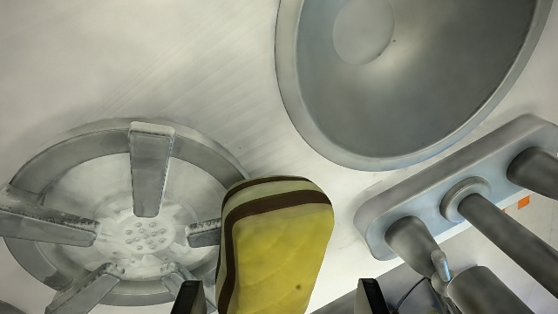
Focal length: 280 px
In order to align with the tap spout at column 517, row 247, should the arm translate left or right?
Right
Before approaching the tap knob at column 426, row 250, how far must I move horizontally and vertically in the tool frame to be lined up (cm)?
Right: 9.5 cm / down: 3.2 cm
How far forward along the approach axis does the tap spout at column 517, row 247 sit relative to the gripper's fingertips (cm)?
3.8 cm
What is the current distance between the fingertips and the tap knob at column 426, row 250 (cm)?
11.2 cm
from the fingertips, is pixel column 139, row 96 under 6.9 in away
Yes
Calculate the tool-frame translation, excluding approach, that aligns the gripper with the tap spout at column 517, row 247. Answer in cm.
Right: 13.8 cm / down: 1.7 cm
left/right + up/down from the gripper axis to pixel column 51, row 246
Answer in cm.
Left: 12.8 cm / down: 1.2 cm
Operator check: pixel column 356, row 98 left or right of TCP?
Right
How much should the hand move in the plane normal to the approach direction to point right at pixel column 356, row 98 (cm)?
Right: 6.0 cm / up: 4.6 cm
